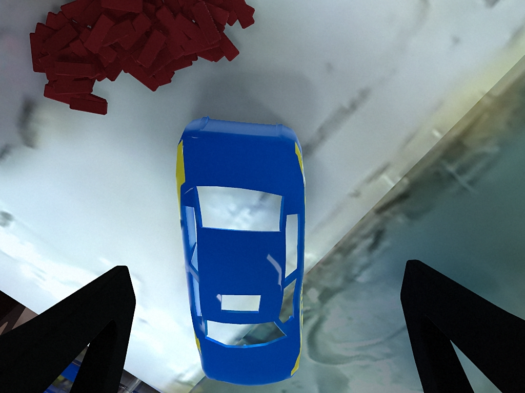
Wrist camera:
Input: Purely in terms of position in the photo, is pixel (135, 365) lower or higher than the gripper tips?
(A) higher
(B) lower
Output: B
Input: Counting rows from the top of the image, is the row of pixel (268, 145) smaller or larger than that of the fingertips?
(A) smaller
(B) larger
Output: A
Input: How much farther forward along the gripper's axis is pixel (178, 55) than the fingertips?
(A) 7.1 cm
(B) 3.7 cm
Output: A
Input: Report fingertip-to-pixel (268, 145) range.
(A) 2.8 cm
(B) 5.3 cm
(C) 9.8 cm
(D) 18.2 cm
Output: B
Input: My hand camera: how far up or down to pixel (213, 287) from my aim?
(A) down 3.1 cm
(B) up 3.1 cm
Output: A
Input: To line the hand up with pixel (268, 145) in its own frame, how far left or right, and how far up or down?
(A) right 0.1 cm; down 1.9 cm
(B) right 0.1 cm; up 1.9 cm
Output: B
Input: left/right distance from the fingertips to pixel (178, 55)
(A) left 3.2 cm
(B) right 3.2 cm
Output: A
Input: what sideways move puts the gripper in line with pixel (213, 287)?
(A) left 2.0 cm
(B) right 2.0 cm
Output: A
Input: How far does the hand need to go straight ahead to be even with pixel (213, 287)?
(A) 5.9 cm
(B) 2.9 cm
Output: B
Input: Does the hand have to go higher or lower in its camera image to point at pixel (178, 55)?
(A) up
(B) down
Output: A
